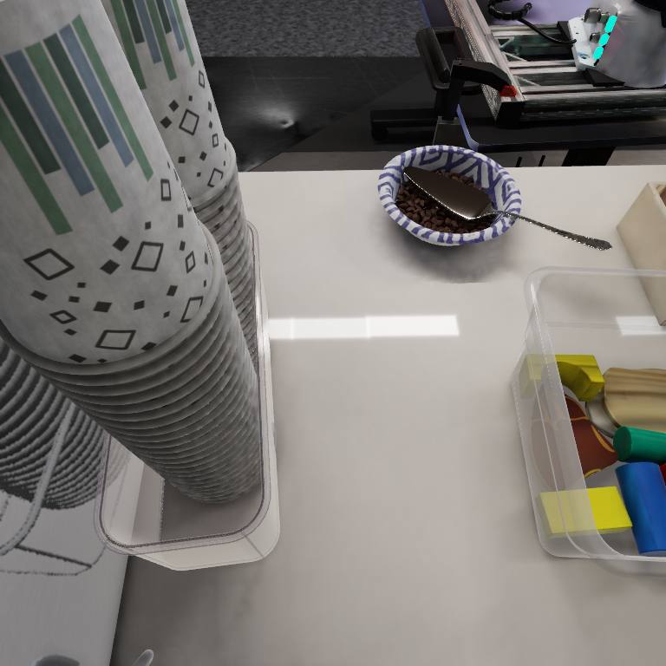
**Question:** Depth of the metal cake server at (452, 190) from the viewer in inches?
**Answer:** 20.3

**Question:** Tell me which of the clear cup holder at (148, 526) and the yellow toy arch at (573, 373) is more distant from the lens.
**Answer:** yellow toy arch

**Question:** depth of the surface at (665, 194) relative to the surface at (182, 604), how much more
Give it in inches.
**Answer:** 6.1

